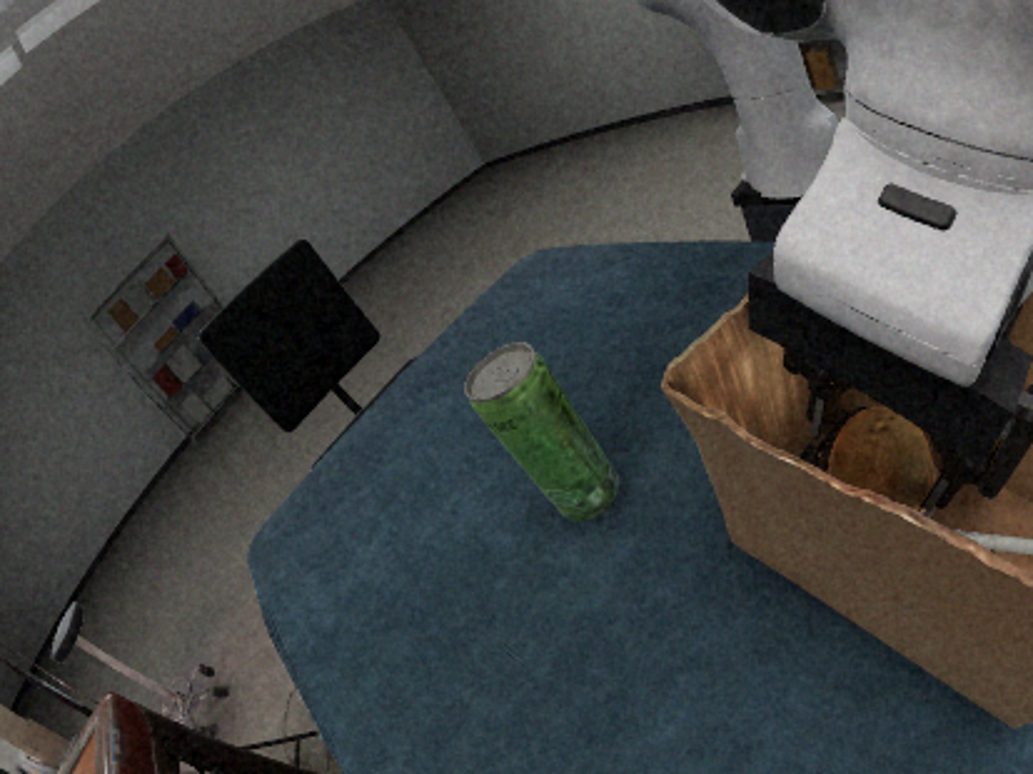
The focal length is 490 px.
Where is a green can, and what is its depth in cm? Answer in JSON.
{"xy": [530, 408], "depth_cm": 30.6}
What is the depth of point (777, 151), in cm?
54.5
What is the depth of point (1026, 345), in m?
0.160
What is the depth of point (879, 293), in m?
0.096
